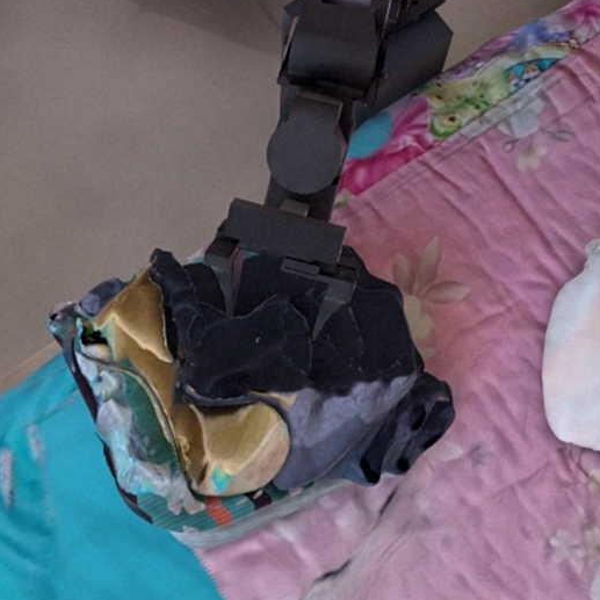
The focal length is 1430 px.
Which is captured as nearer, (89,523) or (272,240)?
(272,240)

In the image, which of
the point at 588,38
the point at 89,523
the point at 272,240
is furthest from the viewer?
the point at 588,38

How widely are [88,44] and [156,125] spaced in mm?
164

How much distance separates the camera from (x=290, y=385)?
135.1 centimetres

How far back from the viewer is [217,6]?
2.21 m

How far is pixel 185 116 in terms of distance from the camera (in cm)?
216.7

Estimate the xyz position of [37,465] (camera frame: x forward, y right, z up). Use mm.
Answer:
(1518, -277, -176)

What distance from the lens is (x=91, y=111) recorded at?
2166 mm

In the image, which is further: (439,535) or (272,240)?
(439,535)

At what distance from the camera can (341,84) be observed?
1.15 metres

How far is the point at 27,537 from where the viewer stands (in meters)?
1.49

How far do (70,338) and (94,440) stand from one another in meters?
0.16

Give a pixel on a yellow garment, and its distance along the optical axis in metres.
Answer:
(226, 464), 1.342 metres

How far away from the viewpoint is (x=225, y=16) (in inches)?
87.00

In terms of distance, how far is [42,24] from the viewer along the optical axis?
2199 mm

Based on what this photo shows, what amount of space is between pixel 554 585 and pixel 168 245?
85.8cm

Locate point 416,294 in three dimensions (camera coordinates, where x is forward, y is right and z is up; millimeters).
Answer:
(1581, 128, 6)

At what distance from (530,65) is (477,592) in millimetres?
614
